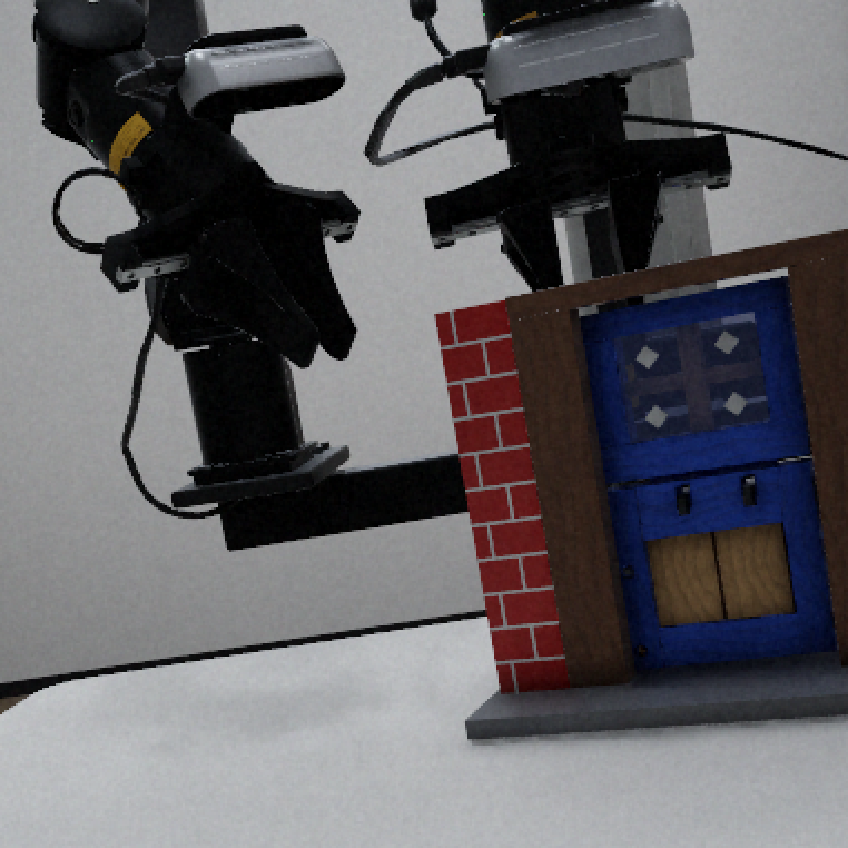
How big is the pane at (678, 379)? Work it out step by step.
Physical size: about 5.9 cm
Edge pixels: (621, 389), (760, 367)
Size in the image = sqrt((760 - 621)^2 + (389 - 367)^2) = 141 px
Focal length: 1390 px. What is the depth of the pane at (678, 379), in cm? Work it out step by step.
Distance = focal length * physical size / size in the image = 1390 * 5.9 / 141 = 58.2 cm
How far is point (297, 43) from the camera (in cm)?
66.9
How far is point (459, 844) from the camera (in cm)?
48.3
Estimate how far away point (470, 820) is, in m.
0.506
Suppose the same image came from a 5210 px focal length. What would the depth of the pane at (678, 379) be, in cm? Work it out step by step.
Distance = focal length * physical size / size in the image = 5210 * 5.9 / 141 = 218.0 cm
